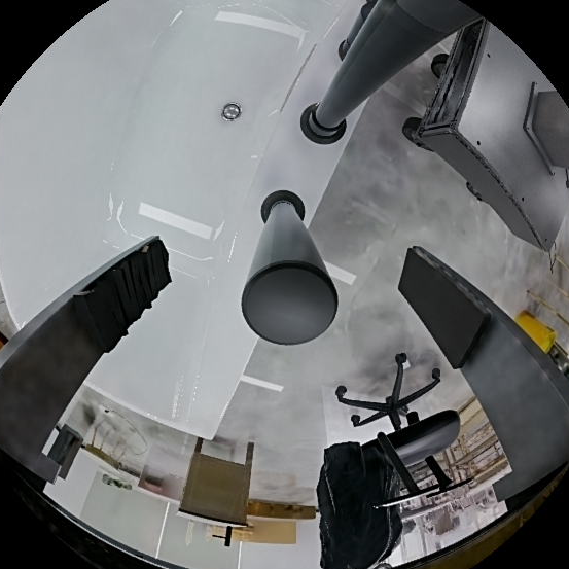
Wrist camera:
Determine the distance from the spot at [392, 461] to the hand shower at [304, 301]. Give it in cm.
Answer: 99.6 centimetres
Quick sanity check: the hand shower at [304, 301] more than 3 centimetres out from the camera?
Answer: yes
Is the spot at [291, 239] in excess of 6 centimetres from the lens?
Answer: yes
